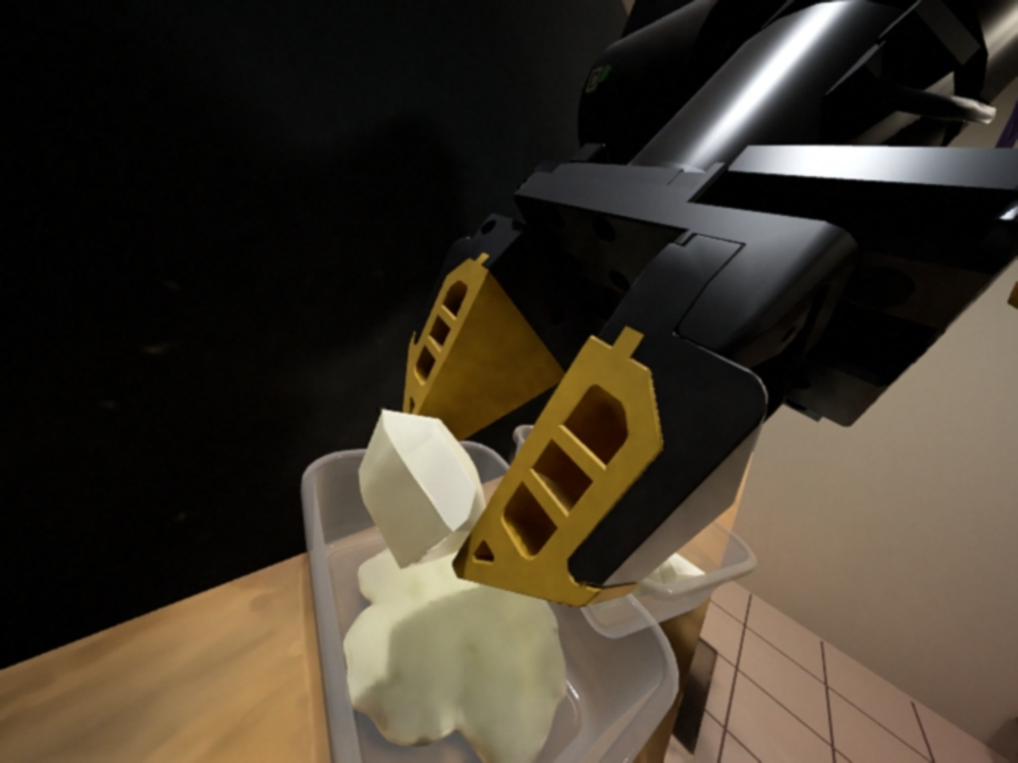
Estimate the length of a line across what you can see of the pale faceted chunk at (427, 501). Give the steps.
Actual size ≈ 4.1 cm
Edges: (382, 410), (453, 553)
Apparent size = √((453 - 382)² + (553 - 410)²) = 160 px
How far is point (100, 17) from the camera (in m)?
0.089
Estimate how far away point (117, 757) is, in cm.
10.0
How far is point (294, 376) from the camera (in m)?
0.158
